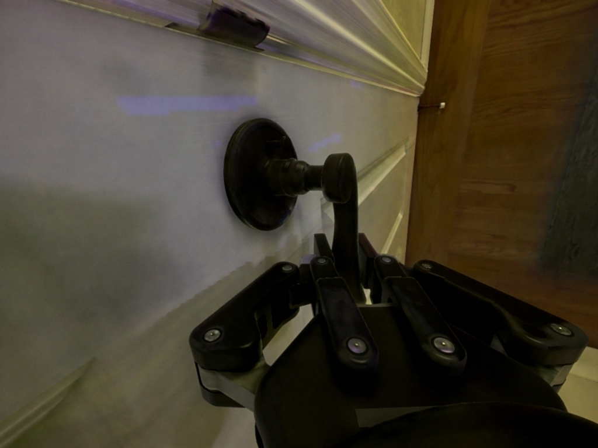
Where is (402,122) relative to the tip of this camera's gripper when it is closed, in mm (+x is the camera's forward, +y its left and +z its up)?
(372, -209, 250)

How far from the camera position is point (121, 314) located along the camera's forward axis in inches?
3.31

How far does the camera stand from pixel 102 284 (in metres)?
0.079

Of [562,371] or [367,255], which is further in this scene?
[367,255]

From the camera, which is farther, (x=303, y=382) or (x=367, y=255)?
(x=367, y=255)

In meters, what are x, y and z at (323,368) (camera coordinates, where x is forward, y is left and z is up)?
(0.070, -0.007, -0.043)

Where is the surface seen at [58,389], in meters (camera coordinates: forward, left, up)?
(0.073, 0.075, -0.051)

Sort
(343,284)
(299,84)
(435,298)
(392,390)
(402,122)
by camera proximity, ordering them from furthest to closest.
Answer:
(402,122) → (299,84) → (435,298) → (343,284) → (392,390)

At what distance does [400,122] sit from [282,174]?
20.04 inches

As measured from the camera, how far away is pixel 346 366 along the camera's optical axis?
0.064 metres

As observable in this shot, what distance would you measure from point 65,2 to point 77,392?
0.392 feet

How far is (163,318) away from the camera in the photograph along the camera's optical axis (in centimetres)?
9.8

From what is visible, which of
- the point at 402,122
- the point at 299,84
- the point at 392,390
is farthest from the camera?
the point at 402,122

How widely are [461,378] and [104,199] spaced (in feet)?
0.398

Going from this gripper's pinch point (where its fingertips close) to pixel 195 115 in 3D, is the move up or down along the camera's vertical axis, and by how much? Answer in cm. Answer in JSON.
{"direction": "up", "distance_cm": 6.2}

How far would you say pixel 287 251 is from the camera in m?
0.175

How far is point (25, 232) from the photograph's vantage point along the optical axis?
0.063m

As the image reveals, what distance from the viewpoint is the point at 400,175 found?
626mm

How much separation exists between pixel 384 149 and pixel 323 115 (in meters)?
0.249

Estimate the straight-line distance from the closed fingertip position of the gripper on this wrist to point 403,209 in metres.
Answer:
0.687

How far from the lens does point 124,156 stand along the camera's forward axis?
3.15 inches

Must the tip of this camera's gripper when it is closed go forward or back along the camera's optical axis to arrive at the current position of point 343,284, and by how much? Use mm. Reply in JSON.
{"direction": "back", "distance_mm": 74}

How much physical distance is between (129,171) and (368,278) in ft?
0.403

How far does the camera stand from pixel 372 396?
0.062 metres

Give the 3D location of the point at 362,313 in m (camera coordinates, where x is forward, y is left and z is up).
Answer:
(0.090, -0.025, -0.034)

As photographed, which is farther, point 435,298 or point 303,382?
point 435,298

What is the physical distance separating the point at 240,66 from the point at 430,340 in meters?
0.141
